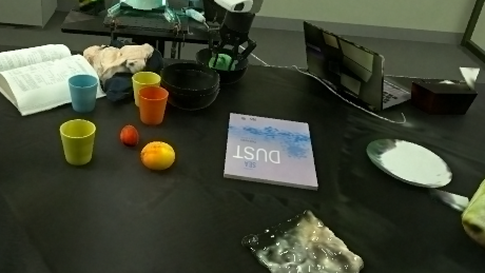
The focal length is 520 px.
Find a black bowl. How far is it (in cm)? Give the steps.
Location: (189, 88)
Endpoints: (160, 76), (219, 82)
Size in pixels = sqrt((219 - 160)**2 + (82 - 76)**2) = 59 px
Actual size ~ 16.7 cm
Distance = focal length * actual size / size in pixels = 520 * 16.7 / 59 = 147.2 cm
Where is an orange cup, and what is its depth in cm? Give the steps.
Location: (152, 103)
Endpoints: (153, 86), (153, 125)
Size in pixels = 125 - 86 = 39 px
Actual size ~ 10.5 cm
Distance = focal length * actual size / size in pixels = 520 * 10.5 / 39 = 140.0 cm
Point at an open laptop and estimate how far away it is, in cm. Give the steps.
Location: (341, 65)
Endpoints: (304, 43), (407, 100)
Size in pixels = sqrt((407 - 304)**2 + (100 - 43)**2) = 118 px
Actual size ~ 35.8 cm
Distance = focal length * actual size / size in pixels = 520 * 35.8 / 118 = 157.8 cm
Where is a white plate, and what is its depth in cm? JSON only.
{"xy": [396, 161], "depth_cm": 128.9}
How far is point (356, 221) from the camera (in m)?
1.082
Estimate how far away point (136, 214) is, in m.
1.042
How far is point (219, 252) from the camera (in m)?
0.971
